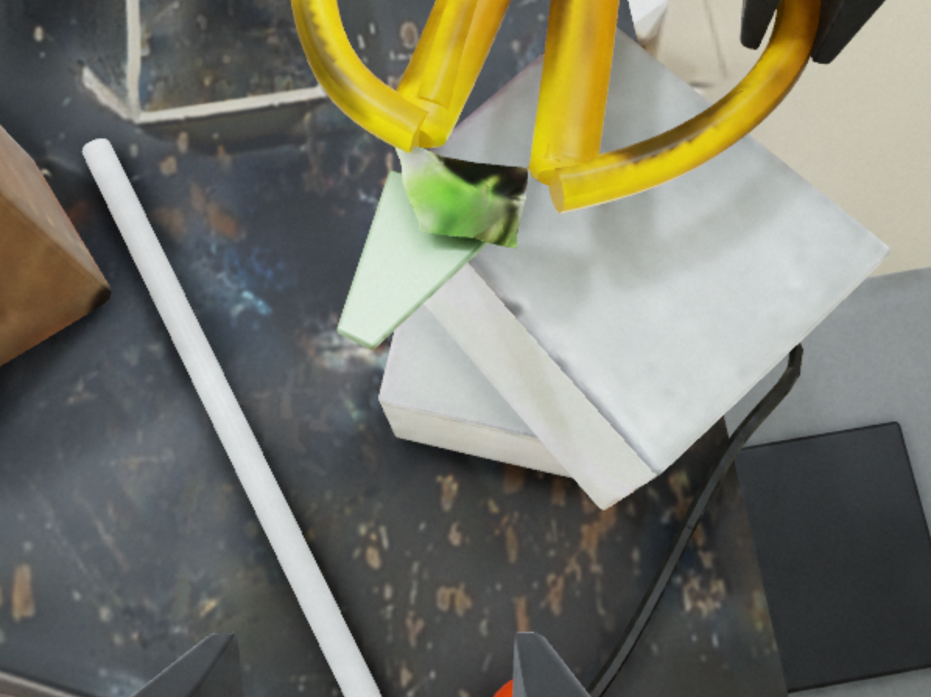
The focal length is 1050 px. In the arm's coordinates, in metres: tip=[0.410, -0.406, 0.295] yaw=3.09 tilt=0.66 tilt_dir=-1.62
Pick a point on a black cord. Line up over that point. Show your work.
Black cord: pixel (771, 399)
Going straight down, the gripper lands at: (429, 632)
Gap right in the picture ≈ 0.116 m
Gap up in the picture ≈ 0.077 m
Picture right, in the arm's axes = (cos(yaw), sin(yaw)) = (cos(3.09), sin(3.09)) = (-0.999, 0.052)
Picture up, in the arm's axes = (-sin(yaw), cos(yaw)) = (-0.052, -0.999)
Move = gap right · picture right + gap up · picture up = 0.116 · (-0.999, 0.052) + 0.077 · (-0.052, -0.999) = (-0.120, -0.071) m
New position = tip + move = (0.410, -0.406) + (-0.120, -0.071) = (0.290, -0.477) m
Length of the move = √((-0.120)² + (-0.071)²) = 0.139 m
Lined up before the move (within 0.02 m)? 0.139 ≥ 0.02, so no
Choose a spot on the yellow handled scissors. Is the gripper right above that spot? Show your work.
Yellow handled scissors: pixel (432, 204)
Going straight down, the gripper lands at: (429, 632)
Gap right in the picture ≈ 0.005 m
Gap up in the picture ≈ 0.075 m
Picture right, in the arm's axes = (cos(yaw), sin(yaw)) = (cos(3.09), sin(3.09)) = (-0.999, 0.052)
Picture up, in the arm's axes = (-sin(yaw), cos(yaw)) = (-0.052, -0.999)
Move = gap right · picture right + gap up · picture up = 0.005 · (-0.999, 0.052) + 0.075 · (-0.052, -0.999) = (-0.009, -0.075) m
New position = tip + move = (0.410, -0.406) + (-0.009, -0.075) = (0.401, -0.481) m
Length of the move = √((-0.009)² + (-0.075)²) = 0.076 m
Lined up (within 0.02 m)? 0.076 ≥ 0.02, so no
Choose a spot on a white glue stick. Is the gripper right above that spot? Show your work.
White glue stick: pixel (215, 400)
Going straight down, the gripper lands at: (429, 632)
Gap right in the picture ≈ -0.071 m
Gap up in the picture ≈ 0.074 m
Picture right, in the arm's axes = (cos(yaw), sin(yaw)) = (cos(3.09), sin(3.09)) = (-0.999, 0.052)
Picture up, in the arm's axes = (-sin(yaw), cos(yaw)) = (-0.052, -0.999)
Move = gap right · picture right + gap up · picture up = -0.071 · (-0.999, 0.052) + 0.074 · (-0.052, -0.999) = (0.067, -0.078) m
New position = tip + move = (0.410, -0.406) + (0.067, -0.078) = (0.477, -0.484) m
Length of the move = √(0.067² + (-0.078)²) = 0.103 m
Lined up (within 0.02 m)? 0.103 ≥ 0.02, so no
